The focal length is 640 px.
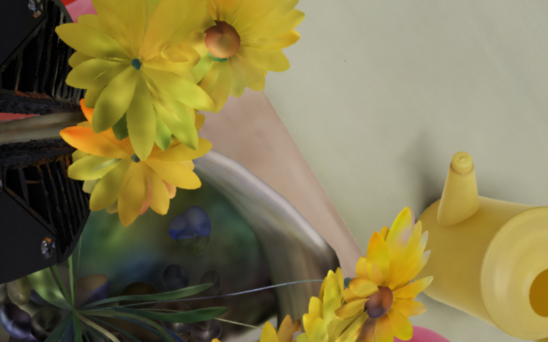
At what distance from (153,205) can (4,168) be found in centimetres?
4.3

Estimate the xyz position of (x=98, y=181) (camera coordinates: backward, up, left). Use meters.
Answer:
(-0.161, -0.003, 0.043)

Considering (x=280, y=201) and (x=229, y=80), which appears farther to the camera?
(x=280, y=201)

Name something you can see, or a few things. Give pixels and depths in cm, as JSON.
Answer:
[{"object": "yellow watering can", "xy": [546, 255], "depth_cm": 44.8}]

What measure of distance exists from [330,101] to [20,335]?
335 mm

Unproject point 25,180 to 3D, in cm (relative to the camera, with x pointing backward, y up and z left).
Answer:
(-14.0, -0.2, 5.3)

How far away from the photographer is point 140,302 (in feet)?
0.806

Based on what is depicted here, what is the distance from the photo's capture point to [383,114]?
0.532 m

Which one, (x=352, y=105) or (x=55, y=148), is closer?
(x=55, y=148)

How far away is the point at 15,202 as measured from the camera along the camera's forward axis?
0.449 ft

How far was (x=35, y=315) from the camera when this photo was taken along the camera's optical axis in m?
0.237

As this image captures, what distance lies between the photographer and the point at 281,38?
16.7 centimetres

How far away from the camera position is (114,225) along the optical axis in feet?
0.801

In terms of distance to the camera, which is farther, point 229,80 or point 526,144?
point 526,144

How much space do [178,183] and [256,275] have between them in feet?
0.322

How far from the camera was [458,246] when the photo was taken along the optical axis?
0.470 m

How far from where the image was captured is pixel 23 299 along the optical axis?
0.770ft

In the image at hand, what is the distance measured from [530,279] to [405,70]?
7.75 inches
